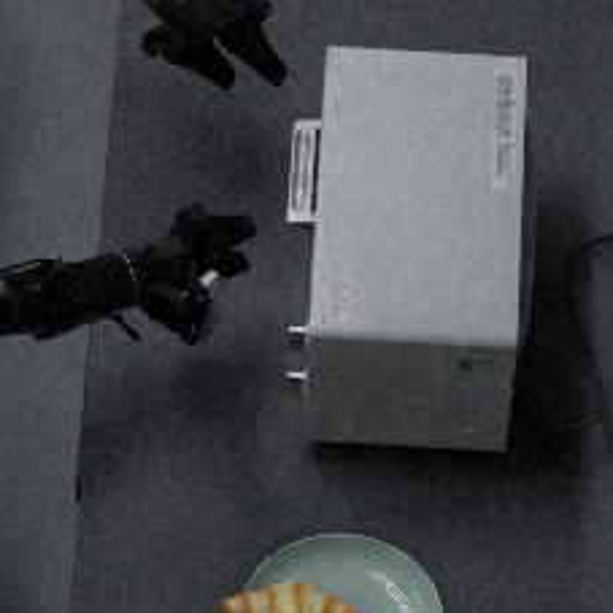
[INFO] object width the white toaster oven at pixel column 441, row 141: 0.22 m
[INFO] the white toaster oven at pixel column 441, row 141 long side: 0.39 m
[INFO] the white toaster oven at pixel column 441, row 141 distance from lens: 4.48 m
